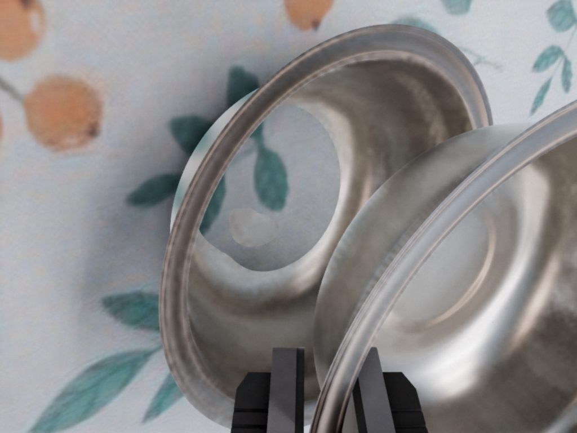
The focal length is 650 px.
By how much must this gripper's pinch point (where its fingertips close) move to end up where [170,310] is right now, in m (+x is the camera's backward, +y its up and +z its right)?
(-0.025, 0.016, -0.037)

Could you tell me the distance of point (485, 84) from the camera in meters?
0.283

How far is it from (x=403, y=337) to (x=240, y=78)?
0.092 meters

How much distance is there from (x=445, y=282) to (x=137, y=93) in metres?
0.102

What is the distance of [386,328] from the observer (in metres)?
0.181

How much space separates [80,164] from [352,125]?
0.099m

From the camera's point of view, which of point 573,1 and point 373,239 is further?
point 573,1

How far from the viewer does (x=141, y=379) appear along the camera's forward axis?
226 millimetres

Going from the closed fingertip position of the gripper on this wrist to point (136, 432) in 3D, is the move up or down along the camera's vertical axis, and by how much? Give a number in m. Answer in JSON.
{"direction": "down", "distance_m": 0.039}

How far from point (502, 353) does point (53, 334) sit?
0.455ft

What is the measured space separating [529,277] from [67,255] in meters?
0.140

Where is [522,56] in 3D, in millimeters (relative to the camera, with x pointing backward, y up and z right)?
(-292, 72, 106)

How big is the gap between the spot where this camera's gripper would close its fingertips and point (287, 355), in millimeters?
14

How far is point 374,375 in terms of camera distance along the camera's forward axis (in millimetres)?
128

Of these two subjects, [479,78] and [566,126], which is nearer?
[566,126]

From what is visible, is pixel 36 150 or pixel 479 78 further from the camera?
pixel 479 78

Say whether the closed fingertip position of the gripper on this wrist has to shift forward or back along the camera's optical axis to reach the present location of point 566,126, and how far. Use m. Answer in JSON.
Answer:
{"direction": "back", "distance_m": 0.026}

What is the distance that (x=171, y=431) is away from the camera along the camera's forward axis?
0.246 meters

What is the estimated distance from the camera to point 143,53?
177mm

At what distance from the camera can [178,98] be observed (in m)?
0.189

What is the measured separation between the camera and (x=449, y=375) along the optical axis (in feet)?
0.652

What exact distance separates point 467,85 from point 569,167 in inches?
1.70

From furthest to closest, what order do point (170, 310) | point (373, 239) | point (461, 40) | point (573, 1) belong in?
point (573, 1), point (461, 40), point (170, 310), point (373, 239)

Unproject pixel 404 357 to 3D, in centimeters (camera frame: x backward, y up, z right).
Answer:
(-19.1, -4.2, 3.4)

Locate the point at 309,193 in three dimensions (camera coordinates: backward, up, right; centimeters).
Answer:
(-23.8, 0.8, 0.8)

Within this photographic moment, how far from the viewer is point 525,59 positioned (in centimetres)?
29.4

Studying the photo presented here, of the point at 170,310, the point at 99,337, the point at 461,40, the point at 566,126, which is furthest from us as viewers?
the point at 461,40
